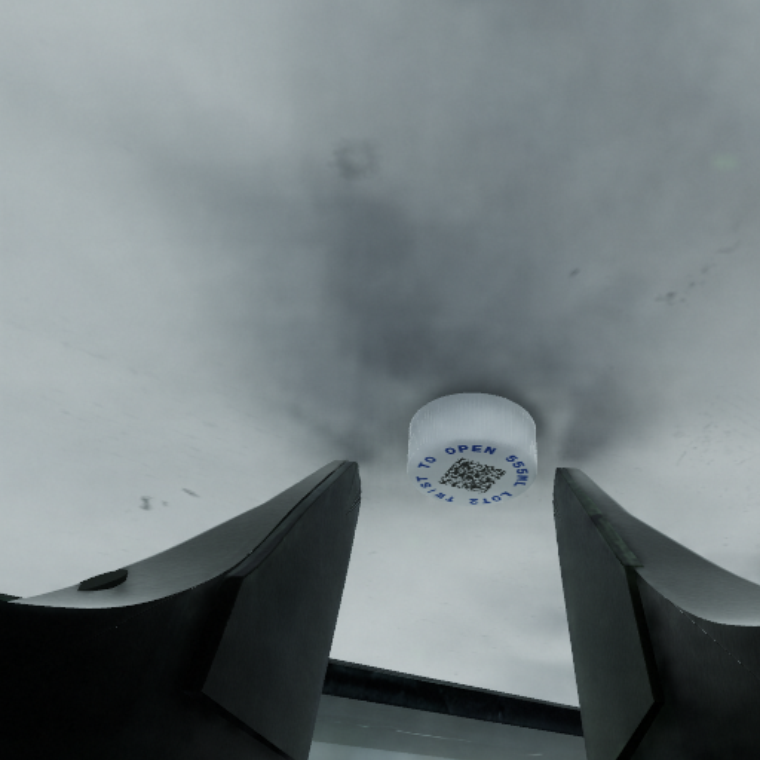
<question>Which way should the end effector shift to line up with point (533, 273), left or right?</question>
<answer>Right</answer>
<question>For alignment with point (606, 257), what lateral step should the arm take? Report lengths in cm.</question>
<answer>Right by 2.8 cm</answer>
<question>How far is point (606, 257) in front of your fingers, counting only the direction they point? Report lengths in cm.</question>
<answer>About 0.7 cm</answer>
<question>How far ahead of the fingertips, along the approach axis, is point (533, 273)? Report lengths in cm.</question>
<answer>About 0.7 cm</answer>
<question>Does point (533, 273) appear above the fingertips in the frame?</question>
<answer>Yes</answer>
